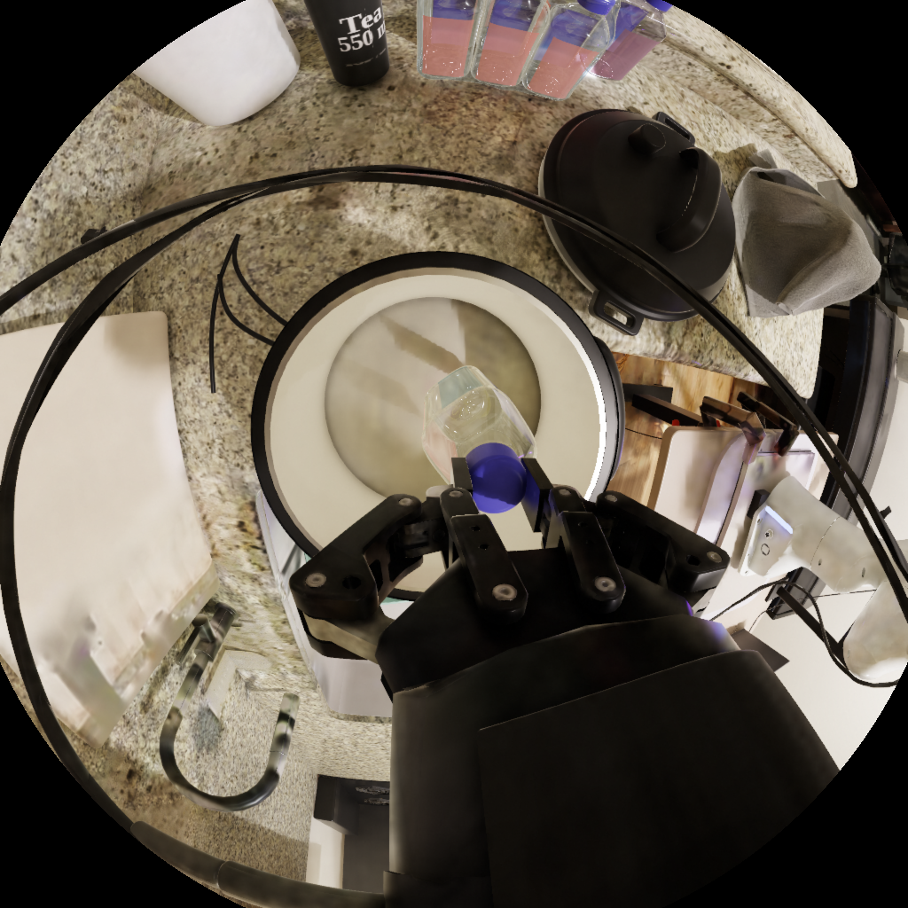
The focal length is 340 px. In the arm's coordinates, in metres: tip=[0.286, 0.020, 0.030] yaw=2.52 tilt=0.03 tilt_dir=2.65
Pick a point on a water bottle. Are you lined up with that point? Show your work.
Water bottle: pixel (461, 406)
Going straight down, the gripper lands at: (486, 462)
Offset right in the image ≈ -0.013 m
Offset up in the image ≈ 0.027 m
Image right, in the arm's axes = (cos(yaw), sin(yaw)) = (cos(2.52), sin(2.52)) = (-0.813, 0.582)
Image up, in the arm's axes = (-sin(yaw), cos(yaw)) = (-0.582, -0.813)
Move = offset right × image right + offset up × image up = -0.013 × (-0.813, 0.582) + 0.027 × (-0.582, -0.813) = (-0.005, -0.030) m
New position = tip + move = (0.286, 0.020) + (-0.005, -0.030) = (0.281, -0.010) m
Distance to move = √((-0.005)² + (-0.030)²) = 0.030 m
Lined up (within 0.02 m)? 0.030 ≥ 0.02, so no
